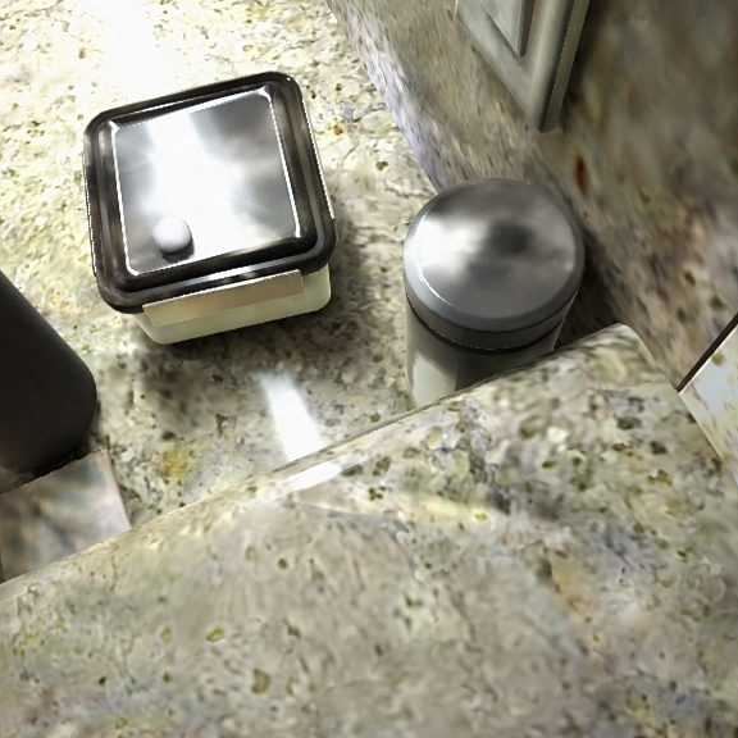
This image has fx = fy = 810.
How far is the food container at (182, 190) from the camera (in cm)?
42.5
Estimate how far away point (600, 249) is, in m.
0.295
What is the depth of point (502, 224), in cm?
30.2
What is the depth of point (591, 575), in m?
0.263
